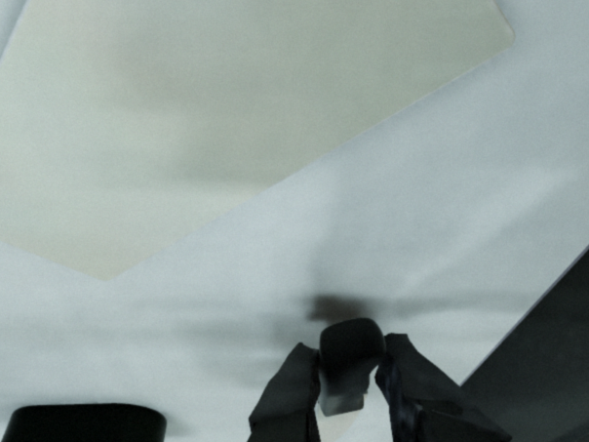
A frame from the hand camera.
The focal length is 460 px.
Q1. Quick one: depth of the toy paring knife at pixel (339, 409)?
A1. 14.7 cm.

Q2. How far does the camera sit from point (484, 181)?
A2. 9.1 cm.

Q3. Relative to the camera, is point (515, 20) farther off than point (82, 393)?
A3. No.

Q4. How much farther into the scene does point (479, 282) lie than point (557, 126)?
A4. 3.9 cm.

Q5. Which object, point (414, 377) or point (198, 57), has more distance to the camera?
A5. Point (414, 377).

